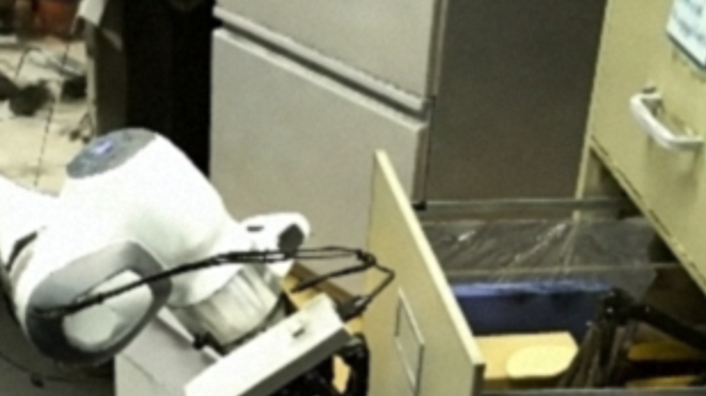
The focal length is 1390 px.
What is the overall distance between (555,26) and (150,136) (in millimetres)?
818

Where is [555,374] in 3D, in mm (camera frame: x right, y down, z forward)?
(184, 160, 1249)

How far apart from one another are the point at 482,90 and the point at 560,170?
24.8 cm

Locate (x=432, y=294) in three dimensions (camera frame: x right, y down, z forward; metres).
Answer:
(0.062, 0.075, 1.075)

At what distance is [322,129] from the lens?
1.739 meters

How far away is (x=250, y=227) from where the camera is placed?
3.745ft

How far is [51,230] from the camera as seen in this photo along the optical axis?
3.383ft

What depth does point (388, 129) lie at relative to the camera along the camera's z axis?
1.649 metres

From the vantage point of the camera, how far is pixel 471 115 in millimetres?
1674

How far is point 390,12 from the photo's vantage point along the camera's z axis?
1599 mm

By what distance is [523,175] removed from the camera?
1.806 m

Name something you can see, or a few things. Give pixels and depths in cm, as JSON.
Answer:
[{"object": "paper note", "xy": [688, 40], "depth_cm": 106.9}, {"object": "small black tripod", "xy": [615, 307], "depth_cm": 117.3}]

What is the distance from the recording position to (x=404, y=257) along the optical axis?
3.818 feet
